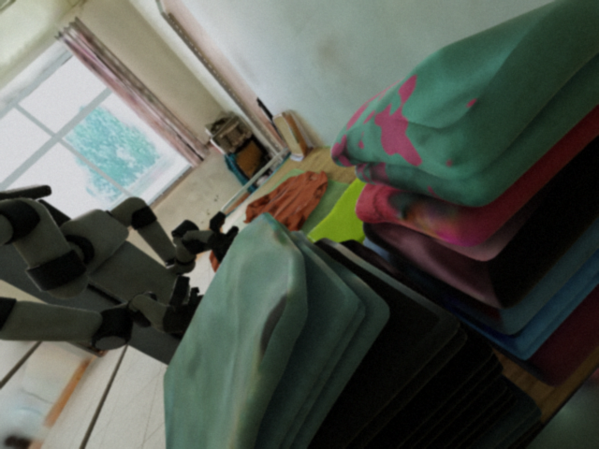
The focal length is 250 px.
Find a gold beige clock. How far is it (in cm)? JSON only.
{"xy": [285, 120], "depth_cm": 153.2}
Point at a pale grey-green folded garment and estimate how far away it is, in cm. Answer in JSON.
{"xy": [293, 301], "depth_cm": 17.3}
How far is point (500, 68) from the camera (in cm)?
16.9
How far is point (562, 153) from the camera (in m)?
0.204
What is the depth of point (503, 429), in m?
0.245
